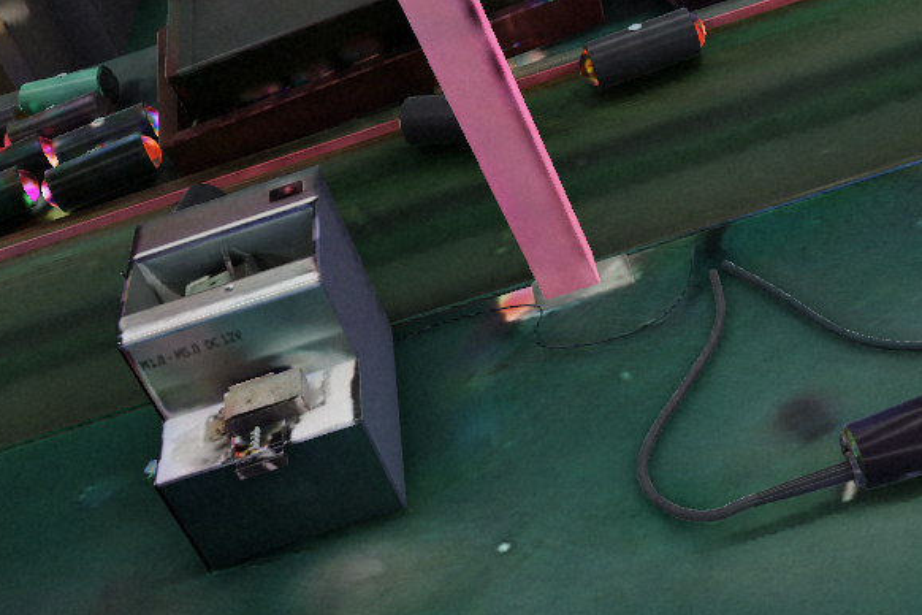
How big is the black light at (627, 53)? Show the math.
Actual size ≈ 11.5 cm
Opposite edges: (579, 71), (703, 26)
Apparent size = √((703 − 579)² + (71 − 26)²) = 132 px
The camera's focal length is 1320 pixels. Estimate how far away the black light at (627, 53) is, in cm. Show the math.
Depth = focal length × actual size ÷ apparent size = 1320 × 11.5 ÷ 132 = 115.0 cm
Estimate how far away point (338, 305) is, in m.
0.81
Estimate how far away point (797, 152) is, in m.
1.02
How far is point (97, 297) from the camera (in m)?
1.14
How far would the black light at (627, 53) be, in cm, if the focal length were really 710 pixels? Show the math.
Depth = focal length × actual size ÷ apparent size = 710 × 11.5 ÷ 132 = 61.9 cm
